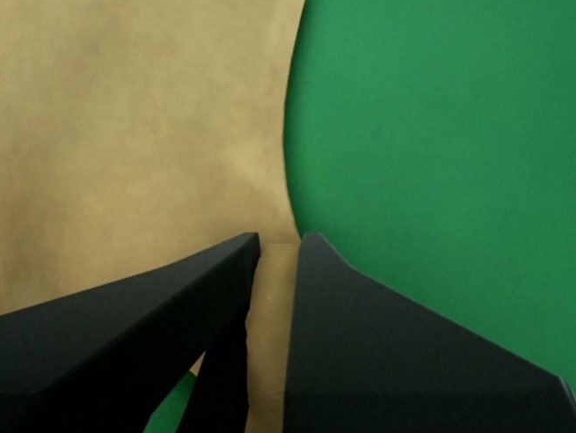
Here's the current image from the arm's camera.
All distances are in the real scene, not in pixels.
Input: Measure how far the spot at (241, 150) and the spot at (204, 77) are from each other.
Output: 1.7cm
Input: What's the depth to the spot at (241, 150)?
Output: 12.0cm
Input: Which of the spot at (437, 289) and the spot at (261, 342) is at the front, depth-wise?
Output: The spot at (261, 342)
